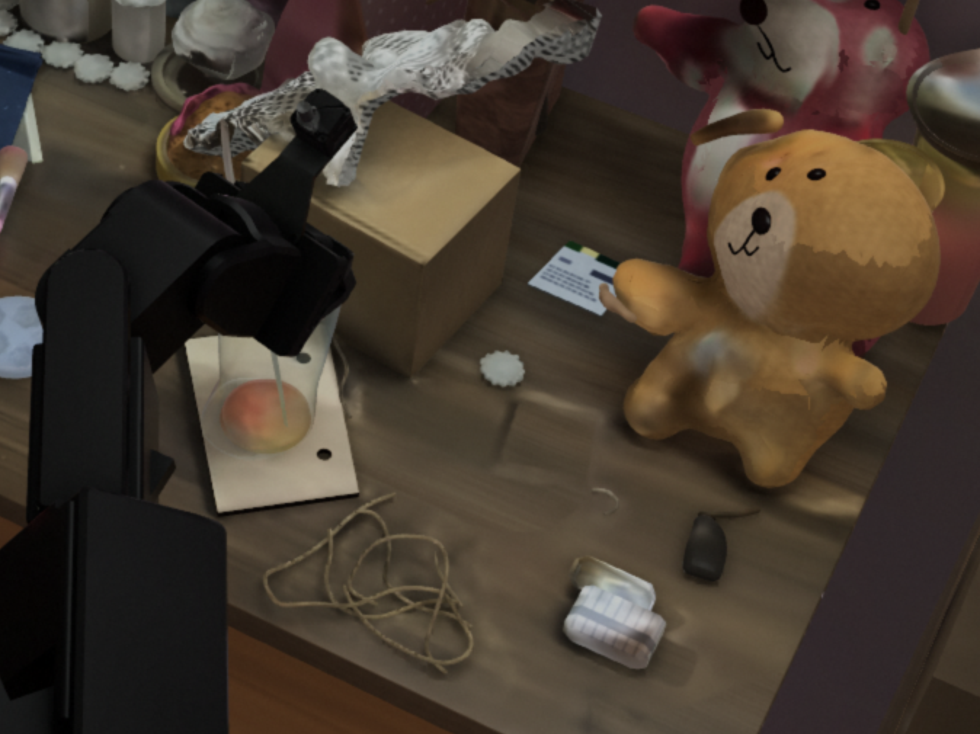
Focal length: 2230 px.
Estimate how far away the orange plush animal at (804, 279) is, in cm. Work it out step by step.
Real span ≈ 24.4 cm
Opposite edges: (644, 436), (910, 177)
Apparent span = √((910 - 644)² + (436 - 177)²) = 371 px
Depth = focal length · real span / apparent span = 2230 · 24.4 / 371 = 146.7 cm
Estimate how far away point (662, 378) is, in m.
1.477
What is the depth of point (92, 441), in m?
1.079
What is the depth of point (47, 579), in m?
1.026
